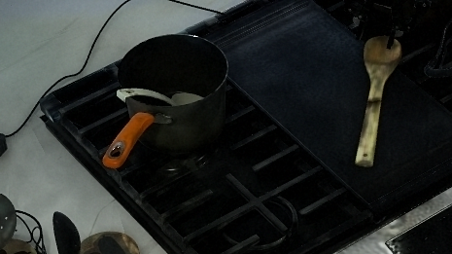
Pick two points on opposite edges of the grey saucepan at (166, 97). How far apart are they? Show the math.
Real span ~ 19.2 cm
Opposite edges: (163, 153), (170, 34)
Span in the image = sqrt((170 - 163)**2 + (153 - 34)**2) = 119 px
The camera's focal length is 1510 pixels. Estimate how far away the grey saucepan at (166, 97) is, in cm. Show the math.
Depth = focal length * real span / span in the image = 1510 * 19.2 / 119 = 243.6 cm
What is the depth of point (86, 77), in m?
2.48
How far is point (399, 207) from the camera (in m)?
2.25
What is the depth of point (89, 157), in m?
2.37
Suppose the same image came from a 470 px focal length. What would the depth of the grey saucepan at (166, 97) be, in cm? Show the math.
Depth = focal length * real span / span in the image = 470 * 19.2 / 119 = 75.8 cm
